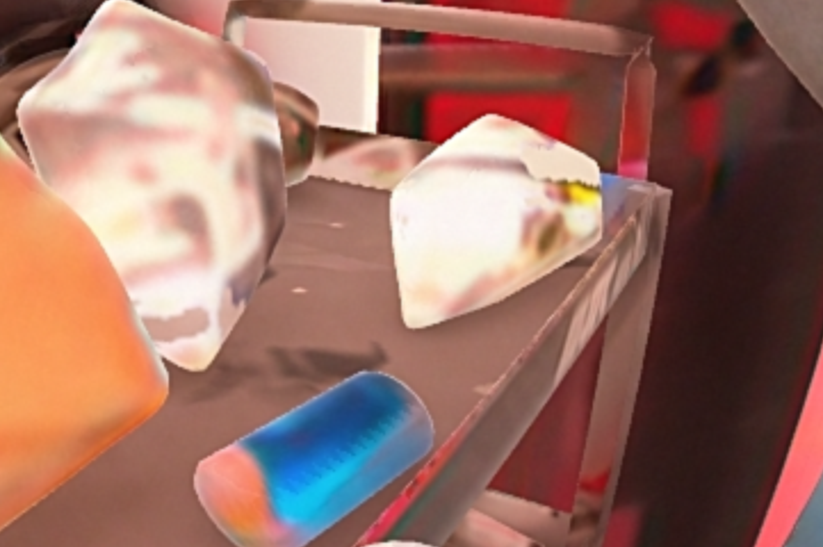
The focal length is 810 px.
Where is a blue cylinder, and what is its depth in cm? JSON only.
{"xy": [242, 491], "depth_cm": 24.3}
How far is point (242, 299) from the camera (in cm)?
37.1
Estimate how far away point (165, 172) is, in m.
0.35
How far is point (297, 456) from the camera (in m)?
0.26
